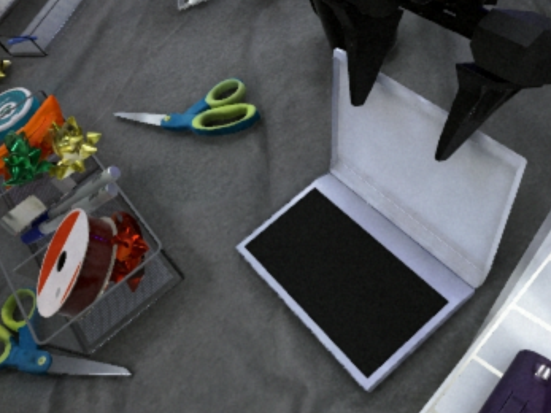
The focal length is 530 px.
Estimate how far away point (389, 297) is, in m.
0.43
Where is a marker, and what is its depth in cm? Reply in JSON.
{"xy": [92, 199], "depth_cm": 50.2}
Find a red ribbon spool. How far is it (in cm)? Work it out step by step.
Location: (67, 266)
Endpoints: (61, 314), (93, 216)
Size in the image = √((93 - 61)² + (314 - 216)²) = 103 px
Actual size ≈ 8.9 cm
Distance from the camera = focal length × actual size / size in the image = 530 × 8.9 / 103 = 45.8 cm
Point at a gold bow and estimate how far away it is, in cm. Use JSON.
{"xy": [61, 142], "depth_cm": 52.6}
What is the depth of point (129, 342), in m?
0.48
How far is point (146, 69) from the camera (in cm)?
69.6
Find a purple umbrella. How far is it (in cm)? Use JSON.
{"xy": [535, 385], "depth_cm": 33.9}
